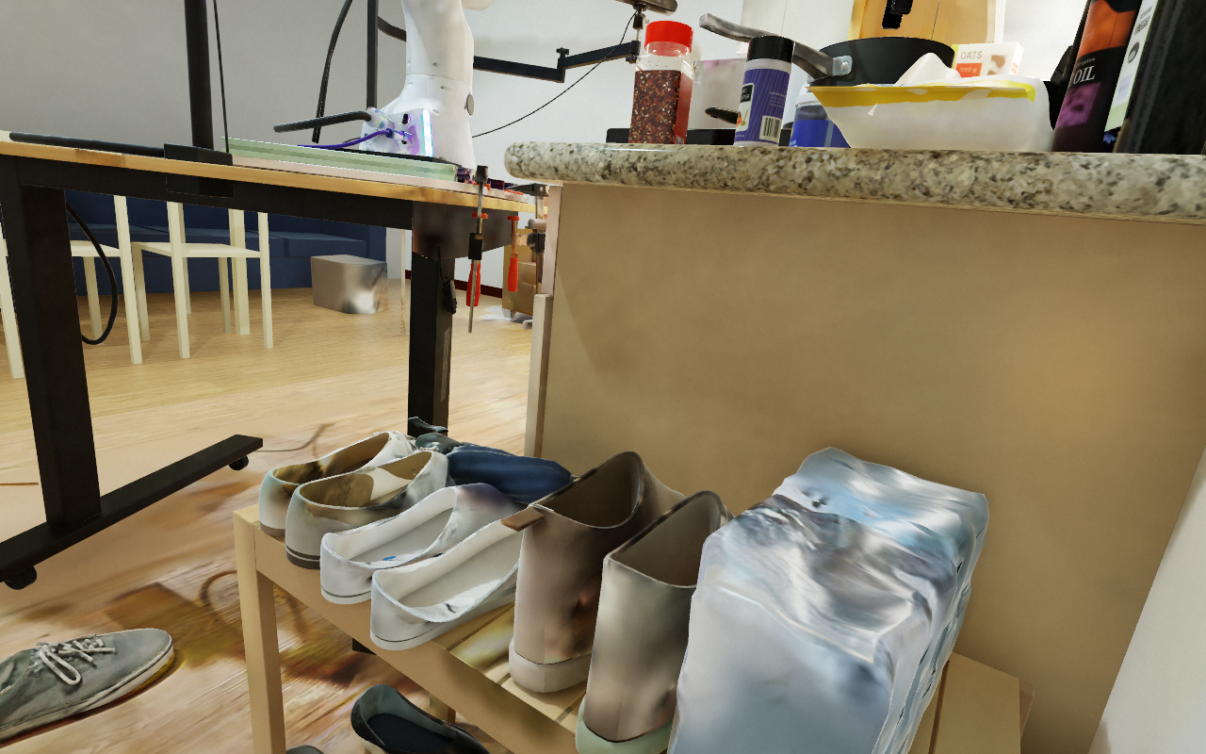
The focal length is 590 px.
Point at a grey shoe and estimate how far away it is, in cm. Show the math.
Pixel: (104, 680)
Endpoints: (68, 640), (92, 708)
Span in the image = √((92 - 68)² + (708 - 640)²) = 72 px
True span ≈ 10.8 cm
Distance from the camera = focal length · true span / span in the image = 590 · 10.8 / 72 = 88.5 cm
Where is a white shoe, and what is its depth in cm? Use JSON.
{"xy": [420, 613], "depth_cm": 41.8}
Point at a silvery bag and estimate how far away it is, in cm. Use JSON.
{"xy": [831, 666], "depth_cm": 25.4}
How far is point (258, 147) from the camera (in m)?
0.88
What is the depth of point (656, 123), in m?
0.69
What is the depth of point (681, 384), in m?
0.62
